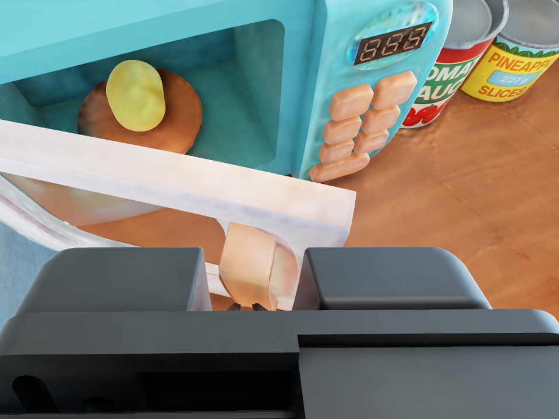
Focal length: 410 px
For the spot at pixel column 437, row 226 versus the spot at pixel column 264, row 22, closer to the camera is the spot at pixel column 264, row 22.
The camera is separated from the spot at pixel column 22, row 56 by 13.1 cm.
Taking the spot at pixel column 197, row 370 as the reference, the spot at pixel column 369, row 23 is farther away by 11.6 cm.
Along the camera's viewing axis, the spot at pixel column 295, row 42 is 16.9 cm out.
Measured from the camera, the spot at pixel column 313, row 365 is 3.9 cm away.
